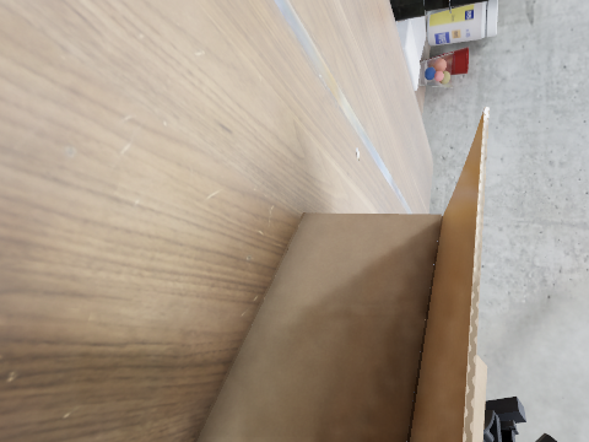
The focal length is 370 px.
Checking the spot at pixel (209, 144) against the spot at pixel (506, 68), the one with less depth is the spot at pixel (209, 144).
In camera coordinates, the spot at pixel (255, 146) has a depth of 29 cm.
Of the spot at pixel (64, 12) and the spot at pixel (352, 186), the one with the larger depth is the spot at pixel (352, 186).
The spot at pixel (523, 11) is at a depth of 114 cm.
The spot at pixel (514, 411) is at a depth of 52 cm.
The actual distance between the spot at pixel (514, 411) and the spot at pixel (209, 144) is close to 57 cm.
